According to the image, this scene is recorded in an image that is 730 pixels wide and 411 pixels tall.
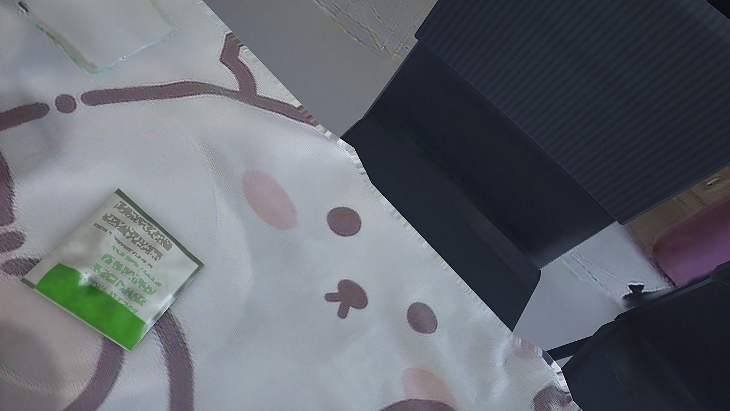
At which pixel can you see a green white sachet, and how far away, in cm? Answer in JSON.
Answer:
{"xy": [126, 262], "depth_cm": 30.4}

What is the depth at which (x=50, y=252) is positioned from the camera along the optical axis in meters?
0.299

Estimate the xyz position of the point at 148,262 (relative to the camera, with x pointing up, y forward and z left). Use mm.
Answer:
(-33, 309, 125)

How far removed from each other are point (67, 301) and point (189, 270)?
0.214ft

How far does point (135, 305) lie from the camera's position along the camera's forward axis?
297 mm

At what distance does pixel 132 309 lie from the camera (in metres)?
0.296

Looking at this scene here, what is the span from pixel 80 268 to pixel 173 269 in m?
0.048

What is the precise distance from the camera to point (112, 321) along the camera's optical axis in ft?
0.955

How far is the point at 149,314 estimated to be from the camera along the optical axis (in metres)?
0.300

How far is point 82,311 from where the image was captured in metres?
0.289

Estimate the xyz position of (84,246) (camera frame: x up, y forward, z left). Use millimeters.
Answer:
(-23, 302, 157)

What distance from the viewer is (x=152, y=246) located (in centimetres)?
31.6

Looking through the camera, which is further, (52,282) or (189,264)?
(189,264)

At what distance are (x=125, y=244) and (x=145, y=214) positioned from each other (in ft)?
0.081

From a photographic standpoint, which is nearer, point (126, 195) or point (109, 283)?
point (109, 283)

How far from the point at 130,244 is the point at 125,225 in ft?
0.041

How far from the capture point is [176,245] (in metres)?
0.325
